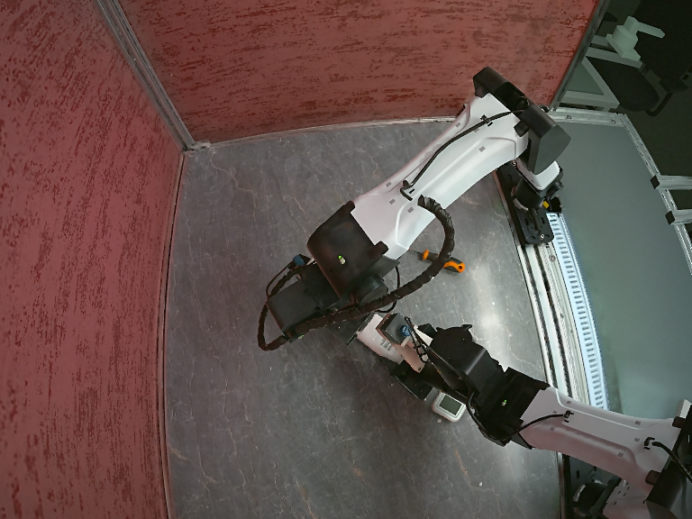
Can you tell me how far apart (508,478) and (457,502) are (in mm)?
100

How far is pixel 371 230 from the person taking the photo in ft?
1.058

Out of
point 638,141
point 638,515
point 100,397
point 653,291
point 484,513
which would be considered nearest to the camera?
point 638,515

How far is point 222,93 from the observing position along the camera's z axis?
2.325 feet

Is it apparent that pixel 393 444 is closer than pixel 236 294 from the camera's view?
Yes

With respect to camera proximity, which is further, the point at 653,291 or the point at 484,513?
the point at 653,291

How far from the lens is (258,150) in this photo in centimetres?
77.3

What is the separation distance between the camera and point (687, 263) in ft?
2.012

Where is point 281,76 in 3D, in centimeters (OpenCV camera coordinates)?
(-14.1, -40.1, 69.1)

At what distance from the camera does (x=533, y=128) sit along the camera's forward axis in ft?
0.861

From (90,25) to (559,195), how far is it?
1012 millimetres

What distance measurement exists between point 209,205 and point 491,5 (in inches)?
28.86

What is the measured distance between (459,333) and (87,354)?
20.21 inches

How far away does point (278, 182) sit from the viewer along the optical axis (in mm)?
733

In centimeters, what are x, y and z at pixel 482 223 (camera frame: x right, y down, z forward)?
(27.7, -7.4, 67.7)

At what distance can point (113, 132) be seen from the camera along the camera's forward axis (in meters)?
0.515

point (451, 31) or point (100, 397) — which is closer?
point (100, 397)

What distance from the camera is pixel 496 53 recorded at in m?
0.657

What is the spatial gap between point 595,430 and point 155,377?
0.706 metres

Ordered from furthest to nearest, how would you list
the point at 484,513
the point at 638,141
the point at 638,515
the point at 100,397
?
the point at 638,141, the point at 484,513, the point at 100,397, the point at 638,515

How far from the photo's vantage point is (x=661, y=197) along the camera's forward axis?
684 millimetres

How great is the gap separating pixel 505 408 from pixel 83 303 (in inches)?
22.96

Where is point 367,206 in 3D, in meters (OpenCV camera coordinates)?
(0.020, -0.049, 0.326)
